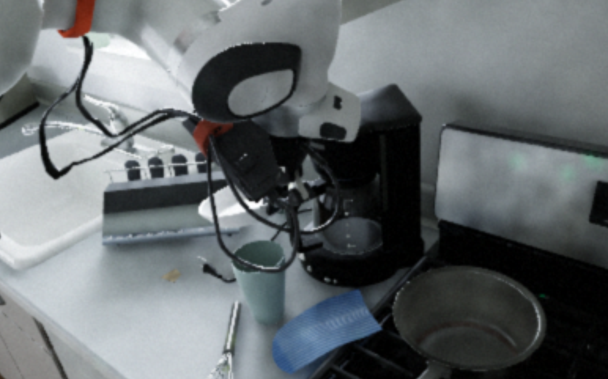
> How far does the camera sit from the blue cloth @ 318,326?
The range from the camera to the blue cloth @ 318,326 is 868 mm.
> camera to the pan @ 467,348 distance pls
The estimated depth of the pan @ 467,348 from the camera is 776 mm.
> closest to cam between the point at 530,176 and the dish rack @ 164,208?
Between the point at 530,176 and the dish rack @ 164,208, the lens is nearest to the point at 530,176.
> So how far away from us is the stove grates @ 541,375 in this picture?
The stove grates @ 541,375 has a depth from the camera of 729 mm.
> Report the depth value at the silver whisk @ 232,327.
Measured from the camera, the silver whisk @ 232,327 is 890 mm away.
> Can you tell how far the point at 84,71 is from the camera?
The range from the camera to the point at 84,71 is 537 mm.
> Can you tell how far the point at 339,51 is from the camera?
The point at 339,51 sits 1101 mm from the camera.
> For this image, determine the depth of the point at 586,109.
The estimated depth of the point at 586,109 from the camera is 834 mm.
